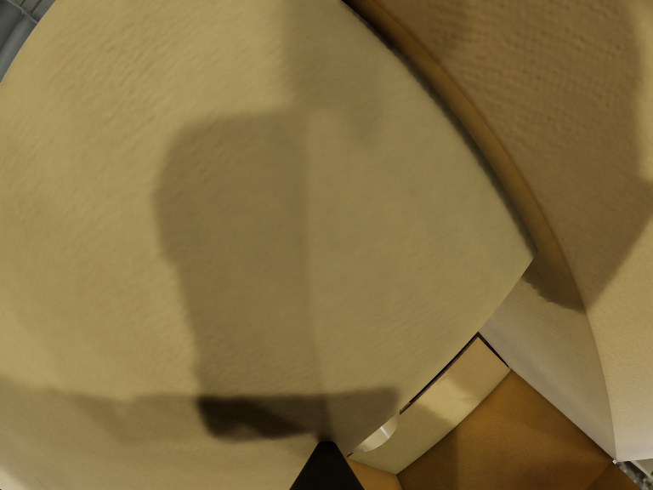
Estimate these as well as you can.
**Is the spot at pixel (x=515, y=201) in front of the spot at pixel (x=598, y=413), as seen from the camera?
A) Yes
B) No**
A

**Please estimate how far the spot at pixel (x=310, y=368) lies from the spot at pixel (x=486, y=344).
A) 77.3 cm
B) 43.5 cm**
B

**between the spot at pixel (x=310, y=368) and the spot at pixel (x=486, y=344) which is further from camera
A) the spot at pixel (x=486, y=344)
B) the spot at pixel (x=310, y=368)**
A

